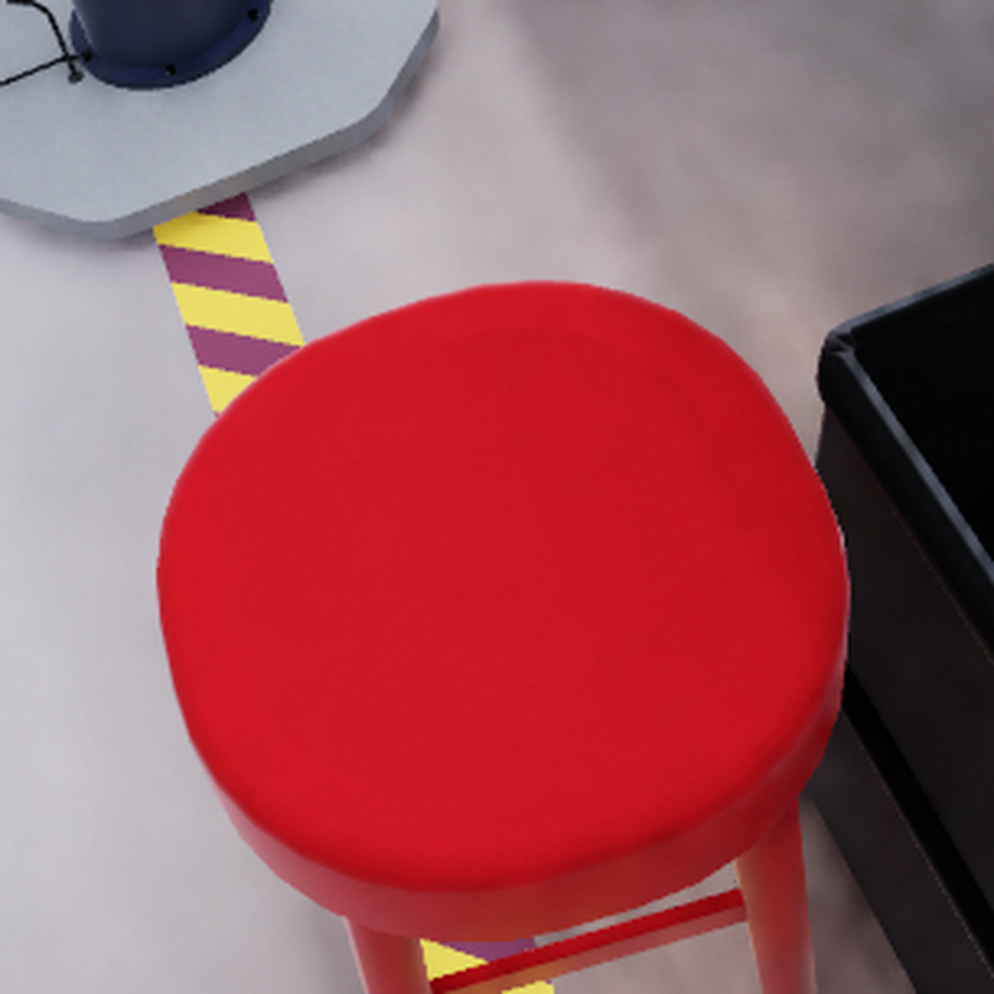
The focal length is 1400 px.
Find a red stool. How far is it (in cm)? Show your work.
Position in the image: (523, 584)
Opposite edges: (202, 771), (850, 584)
Span in the image = √((850 − 202)² + (771 − 584)²) = 674 px
Actual span ≈ 27.4 cm
Distance from the camera = focal length × actual span / span in the image = 1400 × 27.4 / 674 = 56.9 cm
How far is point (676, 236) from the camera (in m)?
1.22
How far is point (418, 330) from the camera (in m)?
0.66
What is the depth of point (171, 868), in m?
1.06
